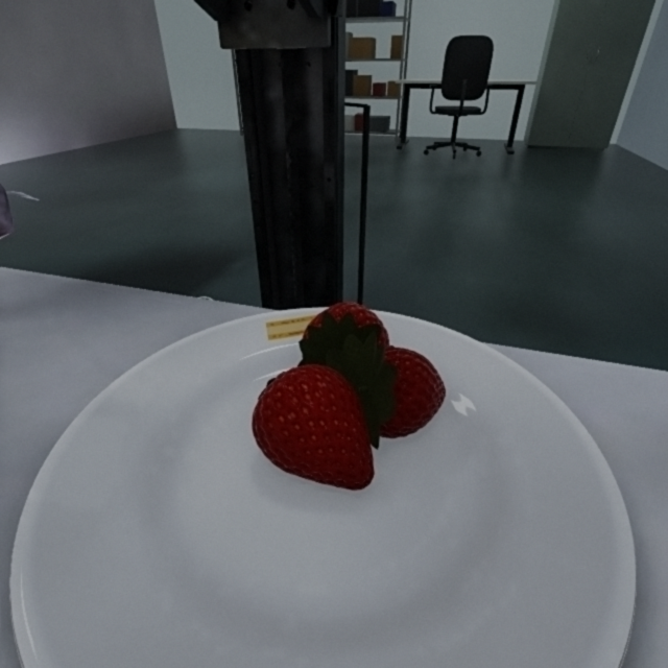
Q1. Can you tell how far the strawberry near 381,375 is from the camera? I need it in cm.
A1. ~12.0 centimetres

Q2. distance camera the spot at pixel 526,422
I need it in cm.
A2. ~13.1 centimetres

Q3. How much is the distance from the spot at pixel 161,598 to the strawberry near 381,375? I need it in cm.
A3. ~7.4 centimetres

